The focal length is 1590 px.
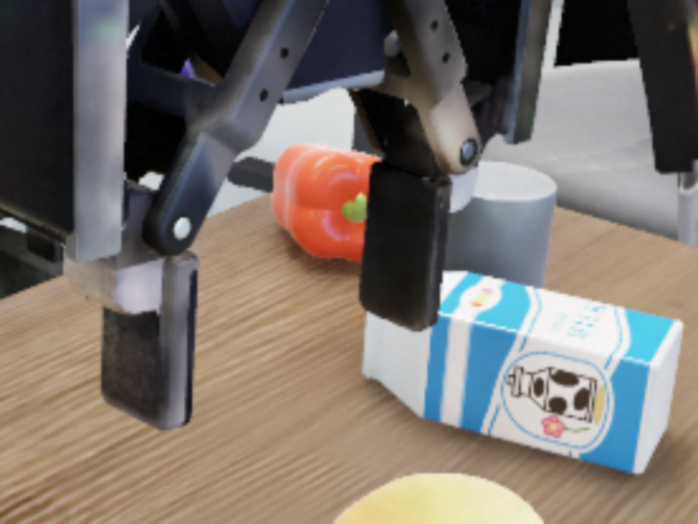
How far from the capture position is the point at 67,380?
546mm

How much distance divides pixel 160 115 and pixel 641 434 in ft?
0.81

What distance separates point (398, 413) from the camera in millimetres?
541

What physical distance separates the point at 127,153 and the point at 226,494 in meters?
0.19

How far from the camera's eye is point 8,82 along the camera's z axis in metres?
0.28

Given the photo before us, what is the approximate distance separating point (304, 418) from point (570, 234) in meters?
0.22

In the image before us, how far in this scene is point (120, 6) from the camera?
272 millimetres

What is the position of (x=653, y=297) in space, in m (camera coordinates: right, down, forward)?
(0.125, 0.014, 0.653)

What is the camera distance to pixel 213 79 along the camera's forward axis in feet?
1.05

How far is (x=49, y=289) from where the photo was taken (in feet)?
2.02

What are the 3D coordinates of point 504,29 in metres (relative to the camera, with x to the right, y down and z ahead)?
(0.036, -0.054, 0.367)

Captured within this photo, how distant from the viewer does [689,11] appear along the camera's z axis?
1.10 m

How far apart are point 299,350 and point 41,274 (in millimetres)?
140

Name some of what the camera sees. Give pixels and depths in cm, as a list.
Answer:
- blue white milk carton (524,380): 51.8 cm

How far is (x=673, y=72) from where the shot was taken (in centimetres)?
111.9
